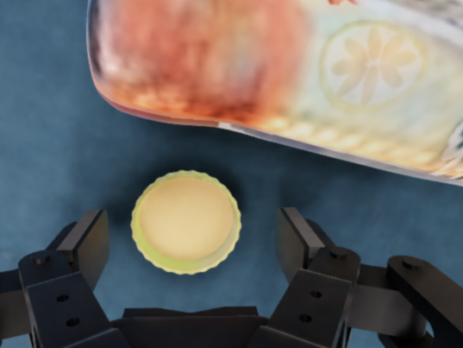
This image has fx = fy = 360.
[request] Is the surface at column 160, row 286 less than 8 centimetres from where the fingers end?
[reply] Yes
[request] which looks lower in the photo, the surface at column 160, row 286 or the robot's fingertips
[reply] The surface at column 160, row 286
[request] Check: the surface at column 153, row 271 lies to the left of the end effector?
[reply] Yes
